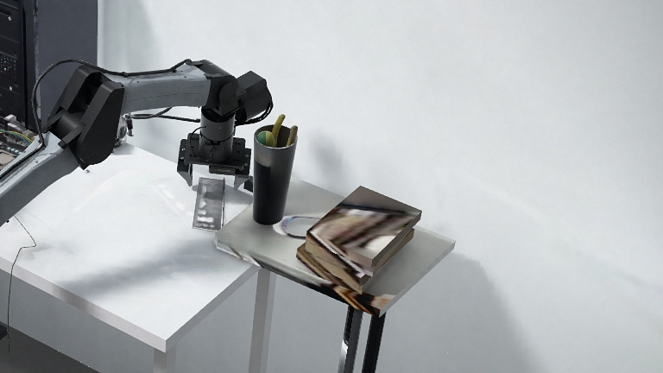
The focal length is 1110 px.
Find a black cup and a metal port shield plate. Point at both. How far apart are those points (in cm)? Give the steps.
Black cup: at (268, 178), depth ≈ 183.8 cm
Metal port shield plate: at (210, 199), depth ≈ 197.7 cm
Gap across the image ≈ 11.7 cm
Depth gap = 197.7 - 183.8 = 13.9 cm
Straight-line distance = √(gap across the image² + depth gap²) = √(11.7² + 13.9²) = 18.2 cm
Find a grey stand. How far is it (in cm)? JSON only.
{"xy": [248, 238], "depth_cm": 185.8}
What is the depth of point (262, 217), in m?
1.89
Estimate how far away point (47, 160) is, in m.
1.61
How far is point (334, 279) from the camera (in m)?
1.77
